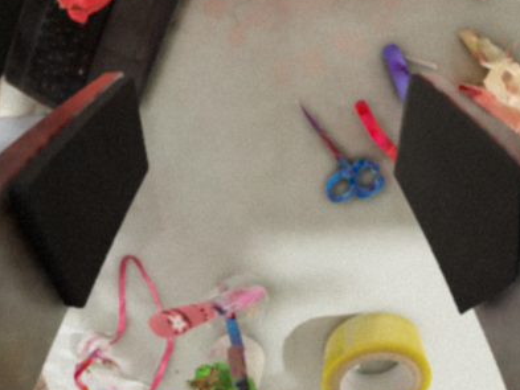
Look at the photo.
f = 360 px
Query: How close are the fingertips to pixel (359, 357), distance-wise? Spell it out.
Result: thirty-three centimetres
